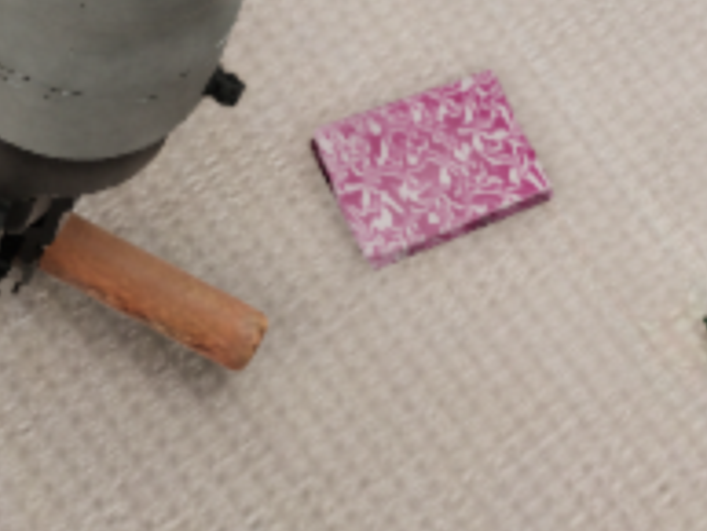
The pink patterned rectangular block at pixel (393, 181) or the point at (60, 170): which one is nearer the camera? -> the point at (60, 170)
How long would a straight line from the point at (459, 155) to the pink patterned rectangular block at pixel (393, 181) be, in meters? -> 0.031 metres
Camera distance of the point at (119, 261), in meters? -> 0.767 metres
Depth estimate for the point at (108, 140), please. Report lengths in meters. -> 0.597 metres
Tell me the distance between the camera and the point at (163, 309). Report lengths in meters. -> 0.768 metres
Report the depth value at the point at (56, 261). Report lengths in meters. -> 0.767 metres
What distance is the point at (481, 130) from the camera at, in meters? -> 0.857 metres
What's the spatial distance between the point at (108, 140) and the point at (481, 130), in meters? -> 0.288 metres
